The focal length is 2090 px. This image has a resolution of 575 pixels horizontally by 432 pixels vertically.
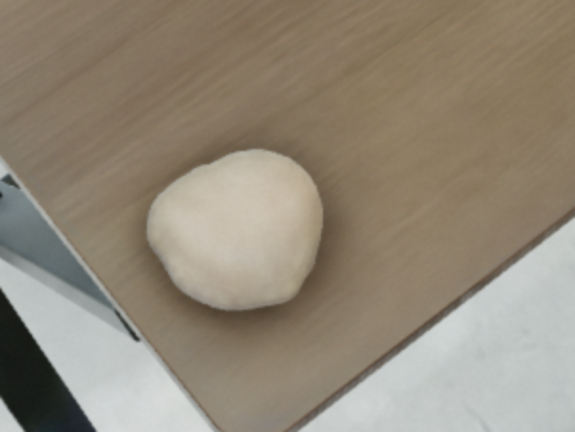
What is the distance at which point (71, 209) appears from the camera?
694mm

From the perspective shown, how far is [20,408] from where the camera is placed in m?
1.069

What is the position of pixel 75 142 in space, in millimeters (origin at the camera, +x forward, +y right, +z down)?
(701, -71, -25)

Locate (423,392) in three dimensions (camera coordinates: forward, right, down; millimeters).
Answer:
(1398, 91, 118)

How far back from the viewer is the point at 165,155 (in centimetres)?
70.0

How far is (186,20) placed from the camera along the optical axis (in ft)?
2.345

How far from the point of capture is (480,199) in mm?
697

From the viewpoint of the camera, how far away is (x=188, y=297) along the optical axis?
68.6 centimetres

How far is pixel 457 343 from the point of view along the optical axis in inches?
55.48

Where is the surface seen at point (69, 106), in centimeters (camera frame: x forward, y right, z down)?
(70.5, -7.3, -3.7)

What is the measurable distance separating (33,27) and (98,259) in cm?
8.5

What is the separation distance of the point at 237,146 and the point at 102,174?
0.046 meters

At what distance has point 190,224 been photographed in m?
0.661

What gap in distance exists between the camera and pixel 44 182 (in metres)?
0.697
